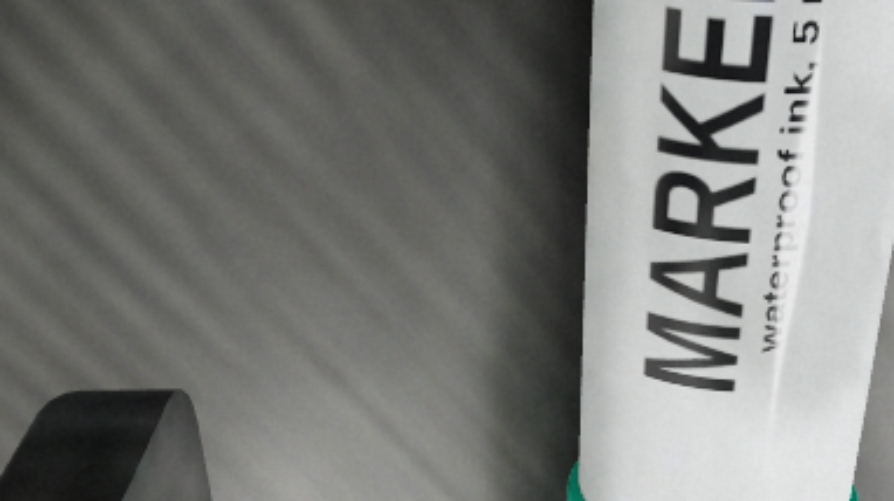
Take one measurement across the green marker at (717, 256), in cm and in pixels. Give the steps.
Real span: about 2.0 cm
Endpoints: (585, 252), (889, 262)
Apparent span = sqrt((889 - 585)^2 + (262 - 252)^2) = 304 px
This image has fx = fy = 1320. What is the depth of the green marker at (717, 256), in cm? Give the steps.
Depth = focal length * real span / apparent span = 1320 * 2.0 / 304 = 8.7 cm
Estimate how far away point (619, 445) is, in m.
0.09
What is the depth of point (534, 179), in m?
0.10
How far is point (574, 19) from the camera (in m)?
0.09
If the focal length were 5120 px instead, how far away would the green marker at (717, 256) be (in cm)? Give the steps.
Depth = focal length * real span / apparent span = 5120 * 2.0 / 304 = 33.7 cm
